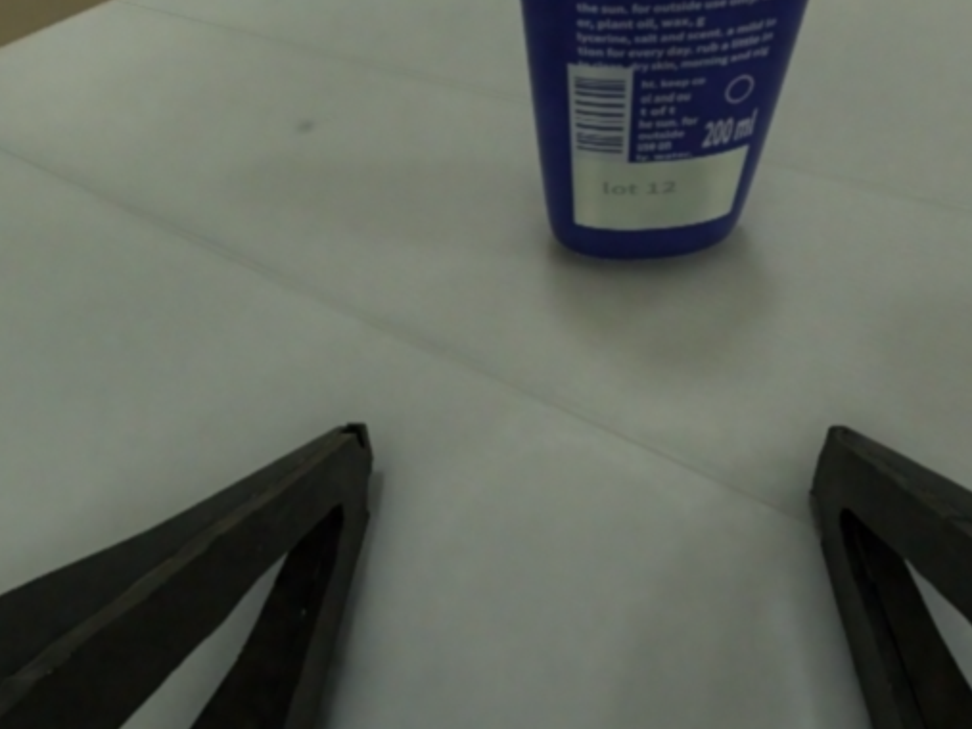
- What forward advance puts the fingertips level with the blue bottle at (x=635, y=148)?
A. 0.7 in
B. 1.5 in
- B
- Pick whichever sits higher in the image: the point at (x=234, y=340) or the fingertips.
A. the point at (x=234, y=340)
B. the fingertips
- A
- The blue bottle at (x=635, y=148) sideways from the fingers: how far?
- right by 0.3 in
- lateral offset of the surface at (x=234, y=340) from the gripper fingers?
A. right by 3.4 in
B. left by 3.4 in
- B
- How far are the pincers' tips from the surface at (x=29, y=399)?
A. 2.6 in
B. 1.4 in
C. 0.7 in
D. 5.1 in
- D
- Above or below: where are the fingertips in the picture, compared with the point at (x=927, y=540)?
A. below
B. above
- B
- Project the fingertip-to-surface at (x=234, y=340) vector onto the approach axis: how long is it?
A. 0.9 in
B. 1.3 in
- B
